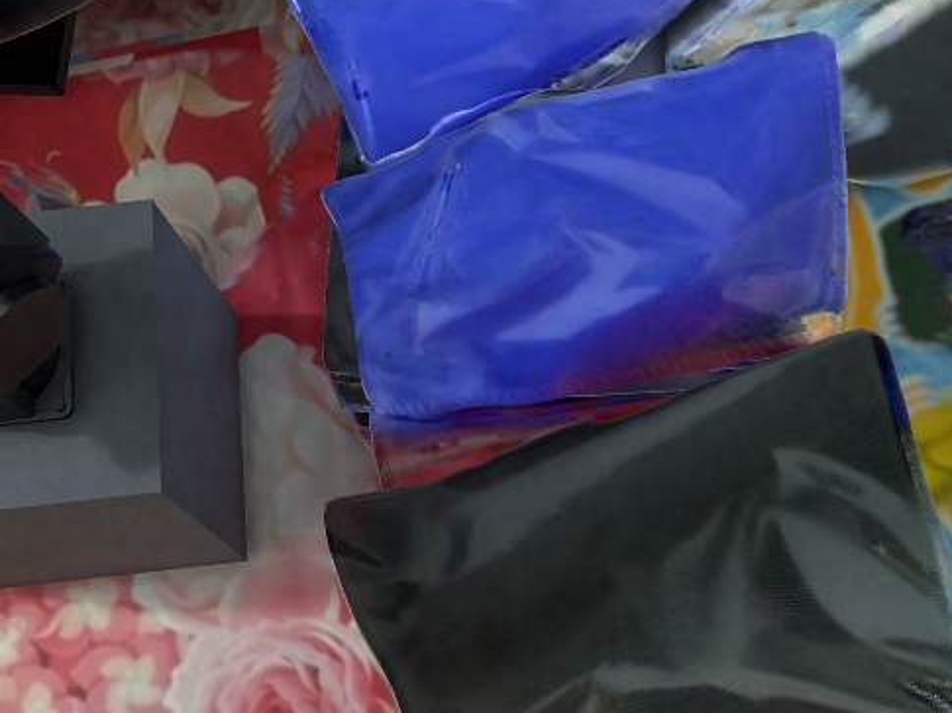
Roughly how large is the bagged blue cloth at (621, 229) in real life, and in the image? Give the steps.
True size ~ 23.7 cm
Opposite edges: (349, 288), (845, 181)
Size in the image = sqrt((845 - 349)**2 + (288 - 181)**2) = 507 px
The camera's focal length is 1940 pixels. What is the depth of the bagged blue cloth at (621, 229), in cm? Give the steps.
Depth = focal length * true size / size in the image = 1940 * 23.7 / 507 = 90.7 cm
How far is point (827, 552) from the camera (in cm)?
81.5
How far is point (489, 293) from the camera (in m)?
0.891
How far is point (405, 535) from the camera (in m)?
0.848
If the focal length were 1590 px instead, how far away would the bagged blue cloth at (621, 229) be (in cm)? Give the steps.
Depth = focal length * true size / size in the image = 1590 * 23.7 / 507 = 74.3 cm
